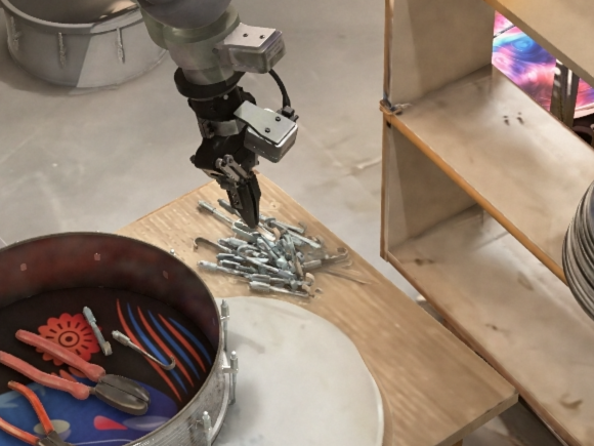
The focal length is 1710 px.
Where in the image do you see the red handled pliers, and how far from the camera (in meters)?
[120,396], 1.752 meters

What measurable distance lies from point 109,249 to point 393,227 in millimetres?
624

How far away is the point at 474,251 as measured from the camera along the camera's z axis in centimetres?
238.9

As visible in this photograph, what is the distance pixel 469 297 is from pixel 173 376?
2.126 feet

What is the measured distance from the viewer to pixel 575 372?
7.301 feet

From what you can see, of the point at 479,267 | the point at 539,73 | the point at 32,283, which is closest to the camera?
the point at 32,283

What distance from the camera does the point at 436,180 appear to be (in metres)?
2.37

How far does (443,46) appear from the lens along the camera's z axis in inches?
87.71

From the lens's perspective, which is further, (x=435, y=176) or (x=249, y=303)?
(x=435, y=176)

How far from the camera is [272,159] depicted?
1696 millimetres

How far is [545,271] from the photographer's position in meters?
2.36

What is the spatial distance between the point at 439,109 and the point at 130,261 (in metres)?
0.57

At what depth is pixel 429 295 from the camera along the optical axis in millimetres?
2334

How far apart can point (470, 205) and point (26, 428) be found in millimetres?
914

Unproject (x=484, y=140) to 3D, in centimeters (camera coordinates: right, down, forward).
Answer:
(24.1, -10.5, 219.0)

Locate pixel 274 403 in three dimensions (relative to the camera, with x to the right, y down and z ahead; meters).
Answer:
(-0.023, 0.187, 1.773)

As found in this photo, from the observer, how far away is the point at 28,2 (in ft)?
9.29

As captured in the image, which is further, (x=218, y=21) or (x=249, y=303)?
(x=249, y=303)
